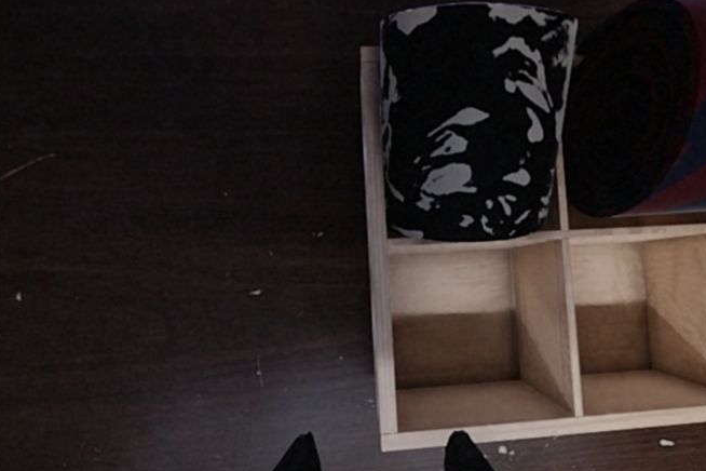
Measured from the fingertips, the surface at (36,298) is 211 mm away.
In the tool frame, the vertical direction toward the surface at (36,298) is down.
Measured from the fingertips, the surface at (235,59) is 201 mm away.
